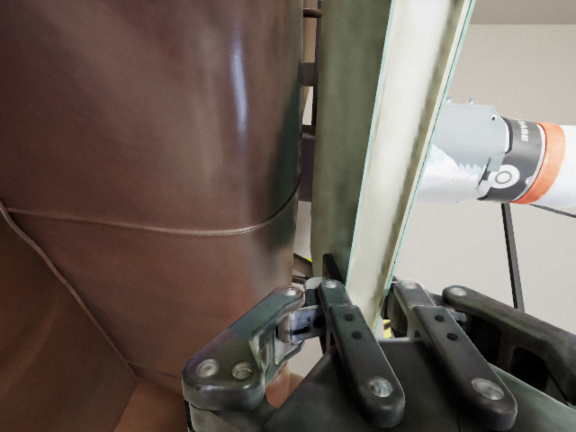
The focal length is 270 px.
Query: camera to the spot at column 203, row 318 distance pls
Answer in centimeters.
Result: 27.0cm
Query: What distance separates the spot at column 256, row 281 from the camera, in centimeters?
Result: 24.8cm
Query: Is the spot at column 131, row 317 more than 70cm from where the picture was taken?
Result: No
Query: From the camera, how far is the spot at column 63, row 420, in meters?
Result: 0.261m
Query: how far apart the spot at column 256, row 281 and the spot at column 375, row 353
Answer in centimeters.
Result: 18.1cm
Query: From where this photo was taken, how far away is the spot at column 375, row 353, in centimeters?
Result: 7.6cm
